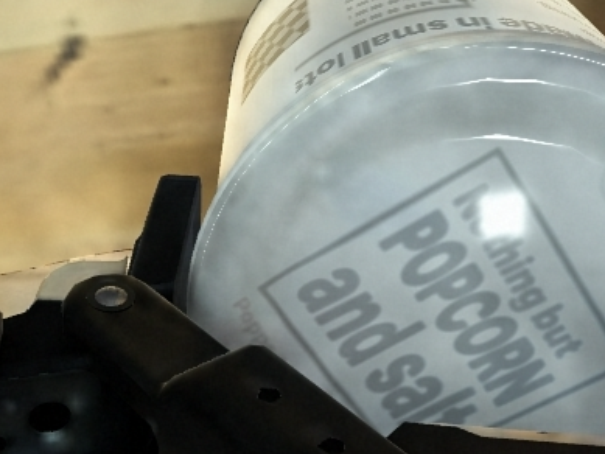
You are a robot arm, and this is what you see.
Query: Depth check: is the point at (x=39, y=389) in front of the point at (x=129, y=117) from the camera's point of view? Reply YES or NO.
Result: YES
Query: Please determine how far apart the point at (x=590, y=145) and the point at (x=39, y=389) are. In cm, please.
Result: 7.4
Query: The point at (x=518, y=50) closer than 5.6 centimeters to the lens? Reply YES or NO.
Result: NO
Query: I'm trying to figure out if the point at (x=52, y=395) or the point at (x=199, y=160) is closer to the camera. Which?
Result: point at (x=52, y=395)
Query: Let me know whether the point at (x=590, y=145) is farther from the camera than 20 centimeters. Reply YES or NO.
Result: NO
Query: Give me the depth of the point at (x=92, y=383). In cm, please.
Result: 11.2
